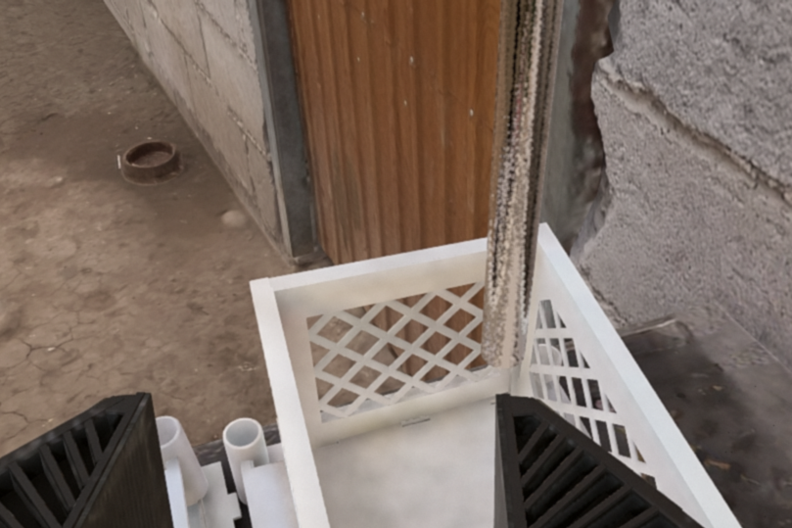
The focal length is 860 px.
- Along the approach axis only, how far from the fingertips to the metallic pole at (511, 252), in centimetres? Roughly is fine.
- 15 centimetres.
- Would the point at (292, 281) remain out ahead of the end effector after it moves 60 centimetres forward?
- Nope.
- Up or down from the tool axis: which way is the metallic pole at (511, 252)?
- Down.
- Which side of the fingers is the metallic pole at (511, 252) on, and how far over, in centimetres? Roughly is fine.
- Right by 3 centimetres.
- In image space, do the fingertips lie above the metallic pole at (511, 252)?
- Nope.
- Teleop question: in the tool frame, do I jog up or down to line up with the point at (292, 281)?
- Down.
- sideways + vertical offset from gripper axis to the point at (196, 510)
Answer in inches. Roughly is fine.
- Left by 5 inches, then down by 10 inches.
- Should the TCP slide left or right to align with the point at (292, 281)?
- Left.
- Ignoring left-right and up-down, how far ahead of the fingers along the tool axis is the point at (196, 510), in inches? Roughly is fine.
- 10 inches.
